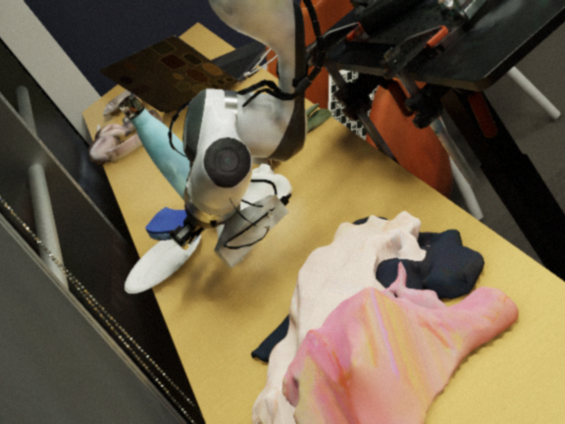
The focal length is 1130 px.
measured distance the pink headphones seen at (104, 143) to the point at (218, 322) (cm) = 119
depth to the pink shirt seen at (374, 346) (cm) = 127
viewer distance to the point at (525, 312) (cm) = 128
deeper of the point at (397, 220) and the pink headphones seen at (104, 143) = pink headphones seen at (104, 143)
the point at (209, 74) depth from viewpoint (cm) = 268
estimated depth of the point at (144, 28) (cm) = 351
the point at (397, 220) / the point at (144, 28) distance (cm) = 214
